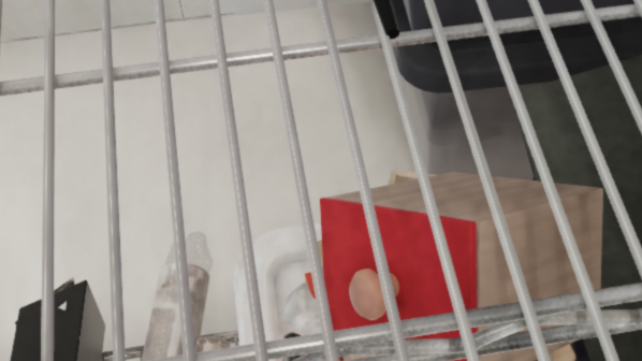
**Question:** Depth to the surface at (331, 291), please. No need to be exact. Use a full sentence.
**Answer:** Along the camera's viewing axis, the surface at (331, 291) is 19 inches out.

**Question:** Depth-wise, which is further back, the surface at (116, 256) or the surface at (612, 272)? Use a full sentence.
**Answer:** In terms of distance to the camera, between the surface at (116, 256) and the surface at (612, 272) the larger belongs to the surface at (612, 272).

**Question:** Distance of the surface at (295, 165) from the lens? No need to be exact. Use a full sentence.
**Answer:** Relative to the camera, the surface at (295, 165) sits at a depth of 11 inches.

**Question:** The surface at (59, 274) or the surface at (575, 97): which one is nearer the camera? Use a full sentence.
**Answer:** Between the surface at (575, 97) and the surface at (59, 274), the nearer to the camera turns out to be the surface at (575, 97).

